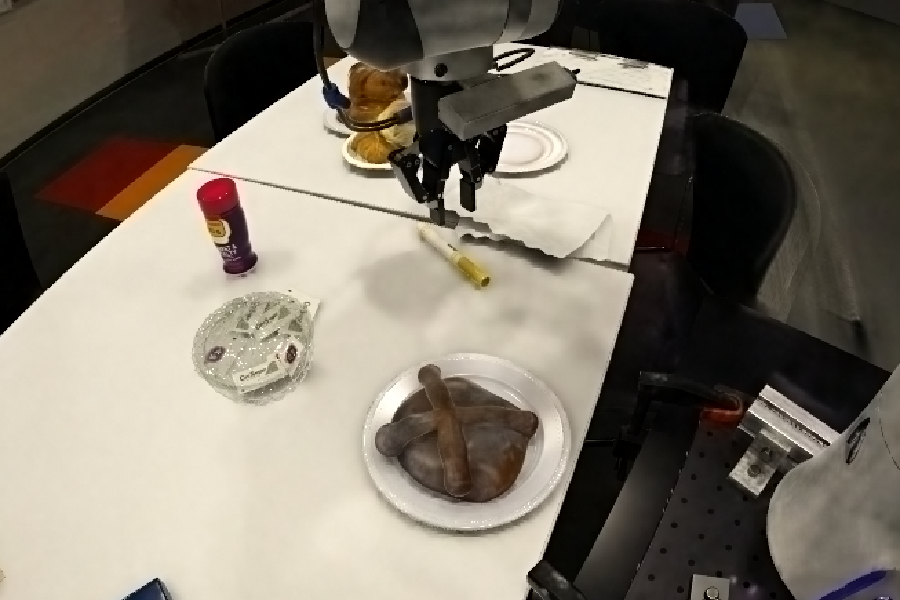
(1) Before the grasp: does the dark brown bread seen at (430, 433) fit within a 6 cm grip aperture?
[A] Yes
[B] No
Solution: B
